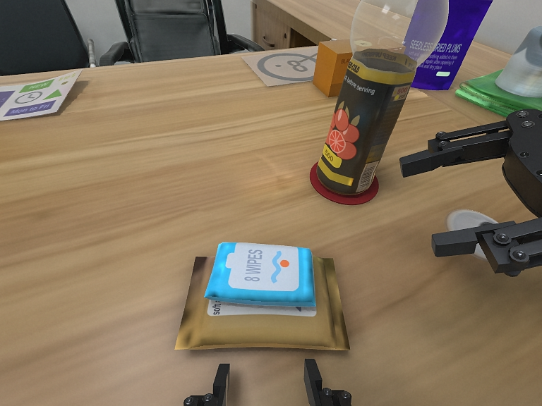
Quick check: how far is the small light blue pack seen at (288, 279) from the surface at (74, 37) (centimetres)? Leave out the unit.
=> 153.2
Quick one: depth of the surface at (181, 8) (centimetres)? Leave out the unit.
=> 99.1
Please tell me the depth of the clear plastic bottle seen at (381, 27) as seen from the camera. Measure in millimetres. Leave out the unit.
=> 186
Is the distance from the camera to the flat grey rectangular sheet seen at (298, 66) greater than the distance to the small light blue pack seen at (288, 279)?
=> yes
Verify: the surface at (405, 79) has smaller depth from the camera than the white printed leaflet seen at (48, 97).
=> yes
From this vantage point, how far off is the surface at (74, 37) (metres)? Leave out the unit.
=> 1.129
